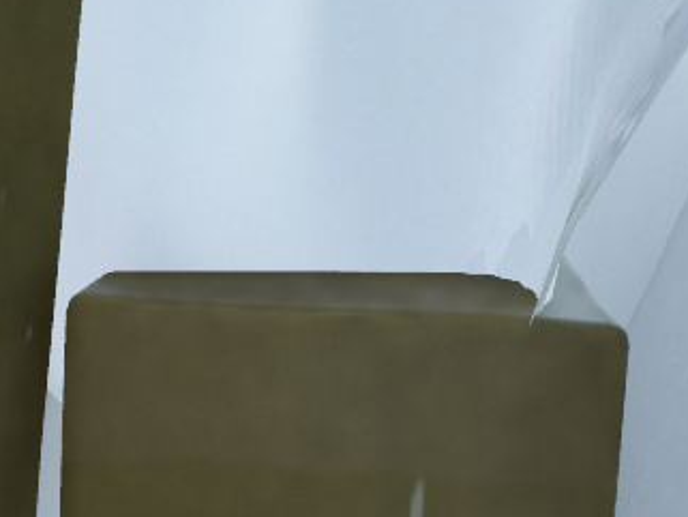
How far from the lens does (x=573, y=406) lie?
0.573 feet

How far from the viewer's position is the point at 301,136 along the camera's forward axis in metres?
0.21

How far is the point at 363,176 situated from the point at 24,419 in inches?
2.38

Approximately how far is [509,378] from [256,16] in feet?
0.22

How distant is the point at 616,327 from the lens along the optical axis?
0.575 feet

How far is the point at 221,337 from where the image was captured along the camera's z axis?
17.4 cm

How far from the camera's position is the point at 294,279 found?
0.639ft

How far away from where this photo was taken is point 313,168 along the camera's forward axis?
20.7 cm

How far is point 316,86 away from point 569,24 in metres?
0.04

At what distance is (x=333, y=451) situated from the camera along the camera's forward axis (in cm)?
17.6

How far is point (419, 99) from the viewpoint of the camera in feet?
0.70

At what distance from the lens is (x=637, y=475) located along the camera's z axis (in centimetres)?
21.7

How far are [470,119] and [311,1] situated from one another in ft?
0.10

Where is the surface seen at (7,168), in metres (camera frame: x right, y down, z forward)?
(-0.040, -0.011, 0.165)

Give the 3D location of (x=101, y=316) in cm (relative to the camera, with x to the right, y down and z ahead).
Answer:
(-3.0, 0.7, 17.4)

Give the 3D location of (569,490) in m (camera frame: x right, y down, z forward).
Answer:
(0.027, 0.028, 0.176)
